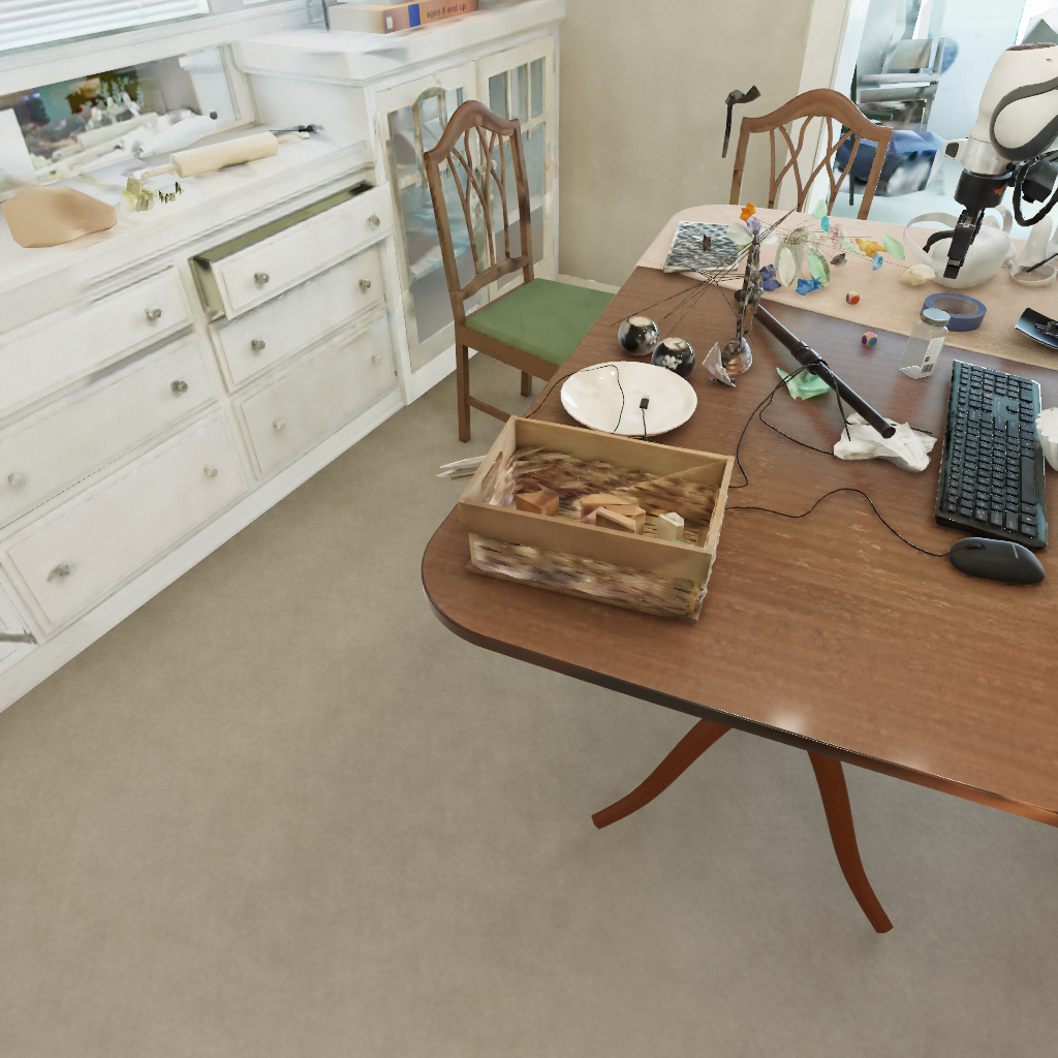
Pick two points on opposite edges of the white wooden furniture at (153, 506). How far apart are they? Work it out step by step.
Real size ≈ 62.9 cm
Edges: (18, 591), (237, 454)
Apparent size = √((237 − 18)² + (591 − 454)²) = 258 px
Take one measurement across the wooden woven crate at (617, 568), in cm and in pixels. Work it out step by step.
Real size ≈ 30.7 cm
Edges: (465, 489), (719, 540)
Apparent size = √((719 − 465)² + (540 − 489)²) = 259 px
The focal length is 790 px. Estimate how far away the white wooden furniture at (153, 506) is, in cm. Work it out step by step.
Depth = focal length × real size ÷ apparent size = 790 × 62.9 ÷ 258 = 192.6 cm
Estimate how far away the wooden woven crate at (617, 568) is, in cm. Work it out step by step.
Depth = focal length × real size ÷ apparent size = 790 × 30.7 ÷ 259 = 93.6 cm
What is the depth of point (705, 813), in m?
1.578
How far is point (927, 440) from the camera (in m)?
1.209
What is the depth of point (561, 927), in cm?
141.6
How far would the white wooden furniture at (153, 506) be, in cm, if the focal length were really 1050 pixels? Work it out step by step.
Depth = focal length × real size ÷ apparent size = 1050 × 62.9 ÷ 258 = 256.0 cm
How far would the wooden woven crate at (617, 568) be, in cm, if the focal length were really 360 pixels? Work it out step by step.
Depth = focal length × real size ÷ apparent size = 360 × 30.7 ÷ 259 = 42.7 cm
